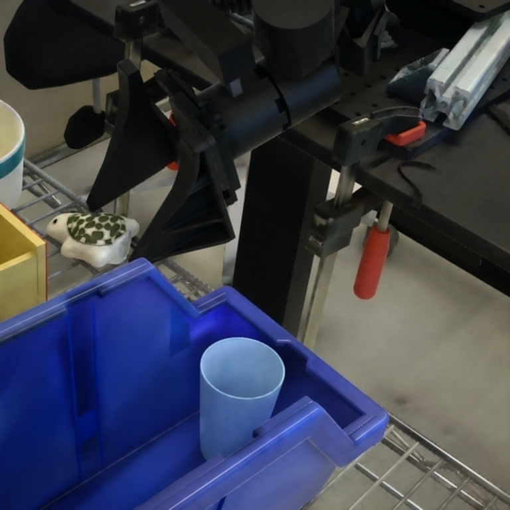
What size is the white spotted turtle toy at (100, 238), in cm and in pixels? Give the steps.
Real span: about 6.5 cm
Edges: (47, 224), (130, 247)
Apparent span = sqrt((130 - 47)^2 + (247 - 224)^2) = 86 px
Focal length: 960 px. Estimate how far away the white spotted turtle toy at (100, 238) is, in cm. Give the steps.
Depth = focal length * real span / apparent span = 960 * 6.5 / 86 = 72.6 cm
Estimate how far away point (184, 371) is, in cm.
59.7
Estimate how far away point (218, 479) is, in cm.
42.0
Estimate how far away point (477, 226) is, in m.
0.764
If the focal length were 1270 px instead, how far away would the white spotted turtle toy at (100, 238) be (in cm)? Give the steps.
Depth = focal length * real span / apparent span = 1270 * 6.5 / 86 = 96.0 cm
